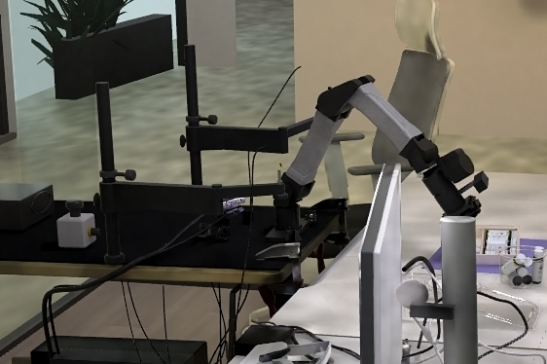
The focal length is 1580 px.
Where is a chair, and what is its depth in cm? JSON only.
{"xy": [424, 101], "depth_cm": 539.6}
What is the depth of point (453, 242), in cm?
250.8
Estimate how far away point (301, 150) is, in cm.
389.4
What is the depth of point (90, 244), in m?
3.928
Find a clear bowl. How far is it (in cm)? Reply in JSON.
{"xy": [514, 277], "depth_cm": 360.4}
